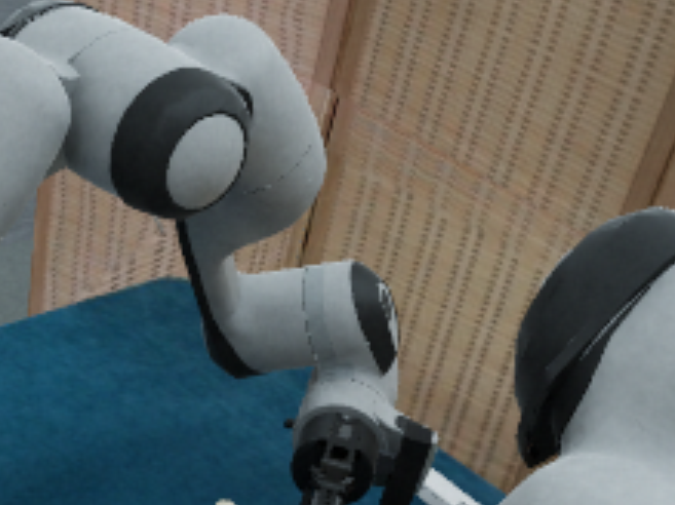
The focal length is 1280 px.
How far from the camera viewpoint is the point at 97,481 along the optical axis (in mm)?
1361

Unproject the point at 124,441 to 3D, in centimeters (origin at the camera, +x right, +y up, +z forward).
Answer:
(-24.2, -21.5, 143.4)

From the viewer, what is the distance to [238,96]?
34.34 inches

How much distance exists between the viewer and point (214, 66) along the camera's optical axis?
92.8 centimetres

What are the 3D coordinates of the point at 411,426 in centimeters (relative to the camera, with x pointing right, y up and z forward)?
(6.6, -15.6, 115.2)

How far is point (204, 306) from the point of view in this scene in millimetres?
1169

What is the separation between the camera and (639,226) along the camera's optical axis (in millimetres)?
508

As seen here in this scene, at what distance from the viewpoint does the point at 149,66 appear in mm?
849

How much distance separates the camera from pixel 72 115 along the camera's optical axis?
85.4 centimetres

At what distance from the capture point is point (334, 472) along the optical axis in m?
1.039

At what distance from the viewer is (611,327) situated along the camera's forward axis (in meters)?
0.483

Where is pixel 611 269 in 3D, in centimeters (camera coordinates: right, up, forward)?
(10.2, -0.7, 49.6)
